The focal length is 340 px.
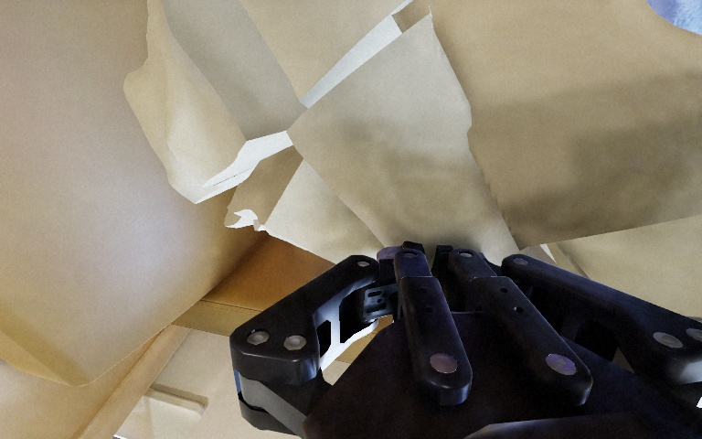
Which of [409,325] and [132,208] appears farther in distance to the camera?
[132,208]

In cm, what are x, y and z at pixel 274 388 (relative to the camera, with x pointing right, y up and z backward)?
(-1.8, -4.1, -8.2)

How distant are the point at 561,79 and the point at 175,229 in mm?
444

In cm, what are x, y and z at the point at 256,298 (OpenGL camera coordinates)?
(-14.6, -12.2, -52.4)

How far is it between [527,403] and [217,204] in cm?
46.6

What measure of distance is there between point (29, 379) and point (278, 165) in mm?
572

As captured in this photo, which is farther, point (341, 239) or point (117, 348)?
point (117, 348)

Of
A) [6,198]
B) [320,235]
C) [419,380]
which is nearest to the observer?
[419,380]

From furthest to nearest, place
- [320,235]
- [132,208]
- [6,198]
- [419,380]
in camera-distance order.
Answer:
[132,208]
[6,198]
[320,235]
[419,380]

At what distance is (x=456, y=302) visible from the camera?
130 mm

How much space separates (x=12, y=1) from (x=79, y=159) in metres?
0.129

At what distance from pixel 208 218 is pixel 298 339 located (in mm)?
426

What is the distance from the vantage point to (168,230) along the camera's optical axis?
425mm

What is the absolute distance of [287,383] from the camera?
82 millimetres

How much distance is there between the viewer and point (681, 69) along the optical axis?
7.4cm

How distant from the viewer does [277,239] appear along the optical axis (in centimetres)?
63.0

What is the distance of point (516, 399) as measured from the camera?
0.071m

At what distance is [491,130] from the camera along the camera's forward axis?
0.110 metres

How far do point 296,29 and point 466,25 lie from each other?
0.058m

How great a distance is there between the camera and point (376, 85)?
0.112m

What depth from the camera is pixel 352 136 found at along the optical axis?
0.132 m

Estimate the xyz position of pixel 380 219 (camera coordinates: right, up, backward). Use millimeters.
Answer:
(13, 0, -146)

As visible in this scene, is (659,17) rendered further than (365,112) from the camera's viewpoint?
No
